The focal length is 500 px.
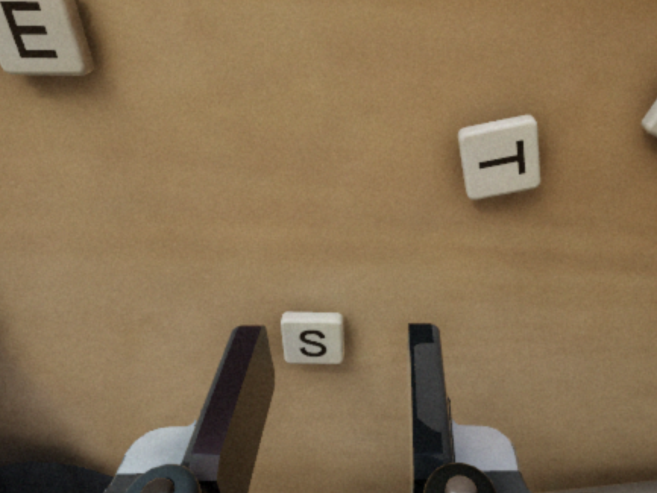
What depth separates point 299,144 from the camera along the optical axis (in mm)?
128

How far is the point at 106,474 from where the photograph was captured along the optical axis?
0.701 ft

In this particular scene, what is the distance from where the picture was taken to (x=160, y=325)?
6.55 inches

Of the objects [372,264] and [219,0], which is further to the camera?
[372,264]

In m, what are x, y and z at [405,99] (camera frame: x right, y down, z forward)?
(0.019, -0.035, 0.119)

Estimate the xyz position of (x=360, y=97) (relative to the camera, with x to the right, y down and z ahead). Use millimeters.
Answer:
(8, -36, 120)

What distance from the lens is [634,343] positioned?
0.501ft

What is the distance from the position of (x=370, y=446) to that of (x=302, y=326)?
6.9 cm

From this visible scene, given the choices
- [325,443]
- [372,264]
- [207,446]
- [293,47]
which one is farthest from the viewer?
[325,443]

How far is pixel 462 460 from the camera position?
8.8 centimetres

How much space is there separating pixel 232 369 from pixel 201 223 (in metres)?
0.050

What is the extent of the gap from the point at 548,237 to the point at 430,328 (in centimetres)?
5.0

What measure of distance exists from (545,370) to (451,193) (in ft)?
0.253

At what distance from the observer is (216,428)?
97 mm

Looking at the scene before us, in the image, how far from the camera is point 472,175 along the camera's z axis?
0.400ft

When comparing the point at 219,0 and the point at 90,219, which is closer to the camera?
the point at 219,0

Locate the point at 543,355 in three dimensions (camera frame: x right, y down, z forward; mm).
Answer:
(72, 37, 159)

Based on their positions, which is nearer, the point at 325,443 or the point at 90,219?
the point at 90,219

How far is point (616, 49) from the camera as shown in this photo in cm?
10.7

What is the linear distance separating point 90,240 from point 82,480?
0.112m

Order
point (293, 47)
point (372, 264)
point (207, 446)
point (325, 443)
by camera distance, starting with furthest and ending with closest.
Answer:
1. point (325, 443)
2. point (372, 264)
3. point (293, 47)
4. point (207, 446)

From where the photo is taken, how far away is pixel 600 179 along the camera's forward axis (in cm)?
12.4
